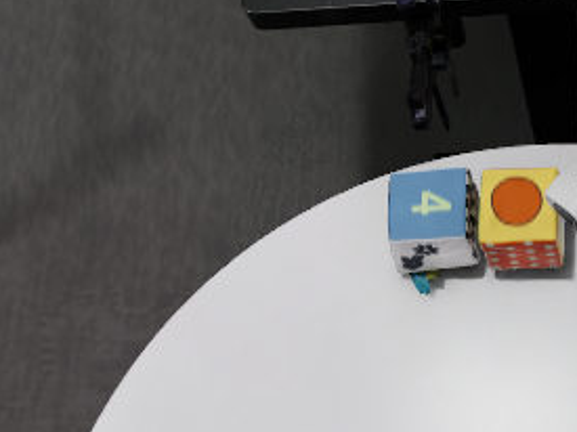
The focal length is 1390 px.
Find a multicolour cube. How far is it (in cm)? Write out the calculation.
Pixel: (519, 225)
Endpoints: (521, 167), (521, 267)
Size in the image = 267 − 167 = 100 px
Actual size ≈ 10.0 cm
Depth = focal length × actual size ÷ size in the image = 1390 × 10.0 ÷ 100 = 139.0 cm
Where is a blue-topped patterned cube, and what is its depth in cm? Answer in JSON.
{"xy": [433, 204], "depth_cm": 132.6}
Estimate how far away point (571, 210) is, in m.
1.10
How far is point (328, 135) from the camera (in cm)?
228.7
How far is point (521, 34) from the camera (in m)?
1.62
